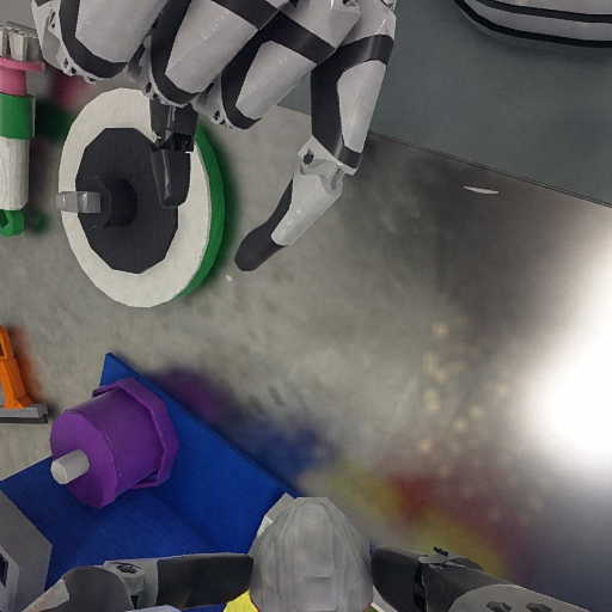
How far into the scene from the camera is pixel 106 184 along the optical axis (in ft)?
0.867

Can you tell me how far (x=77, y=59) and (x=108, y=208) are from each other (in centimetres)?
19.6

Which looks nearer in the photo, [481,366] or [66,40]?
[66,40]

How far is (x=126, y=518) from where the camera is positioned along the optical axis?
1.077ft

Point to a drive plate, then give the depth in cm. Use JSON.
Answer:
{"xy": [109, 196], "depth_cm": 26.3}

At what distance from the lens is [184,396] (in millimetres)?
323

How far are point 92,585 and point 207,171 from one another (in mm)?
227

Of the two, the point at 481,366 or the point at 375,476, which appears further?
the point at 375,476

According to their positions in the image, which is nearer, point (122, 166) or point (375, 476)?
point (375, 476)

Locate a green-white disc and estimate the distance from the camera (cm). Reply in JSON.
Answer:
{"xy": [138, 289], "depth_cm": 30.1}

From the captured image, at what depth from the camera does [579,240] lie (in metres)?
0.189

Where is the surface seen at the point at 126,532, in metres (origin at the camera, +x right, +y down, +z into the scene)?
(-0.131, 0.165, 0.319)

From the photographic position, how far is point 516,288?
204 millimetres

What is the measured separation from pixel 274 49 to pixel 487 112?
2.914 feet

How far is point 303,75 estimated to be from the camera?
107 millimetres

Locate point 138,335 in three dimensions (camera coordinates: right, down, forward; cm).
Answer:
(-12.8, 2.2, 33.5)

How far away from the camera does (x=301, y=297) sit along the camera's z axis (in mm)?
260

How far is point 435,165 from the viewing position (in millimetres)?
210

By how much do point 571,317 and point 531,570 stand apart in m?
0.135

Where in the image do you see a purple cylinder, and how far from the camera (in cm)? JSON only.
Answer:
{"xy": [81, 440], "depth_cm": 30.1}
